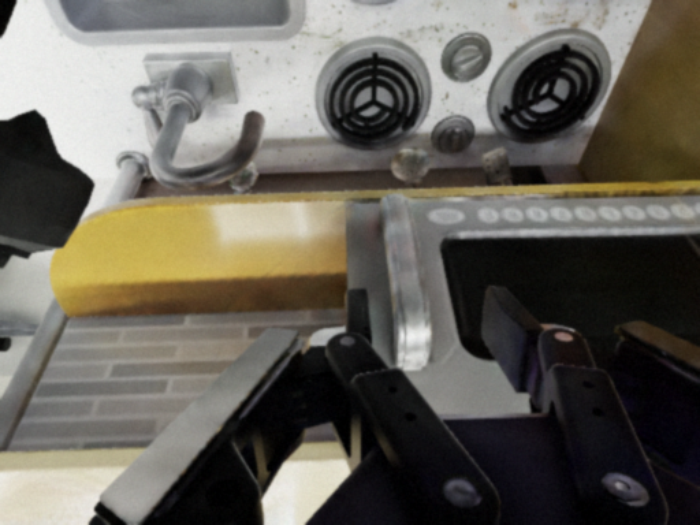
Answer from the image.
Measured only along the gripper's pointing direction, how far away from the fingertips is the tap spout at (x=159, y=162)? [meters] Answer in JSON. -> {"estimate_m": 0.230}
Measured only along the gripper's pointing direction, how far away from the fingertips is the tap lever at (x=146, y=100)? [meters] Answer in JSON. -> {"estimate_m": 0.337}
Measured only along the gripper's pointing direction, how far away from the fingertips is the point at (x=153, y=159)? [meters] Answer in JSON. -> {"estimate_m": 0.235}
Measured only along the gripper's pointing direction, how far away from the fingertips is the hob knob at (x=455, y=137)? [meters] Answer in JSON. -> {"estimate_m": 0.398}
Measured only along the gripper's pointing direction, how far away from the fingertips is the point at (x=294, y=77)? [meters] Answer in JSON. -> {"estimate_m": 0.384}
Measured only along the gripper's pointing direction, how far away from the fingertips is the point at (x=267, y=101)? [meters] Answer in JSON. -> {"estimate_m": 0.397}
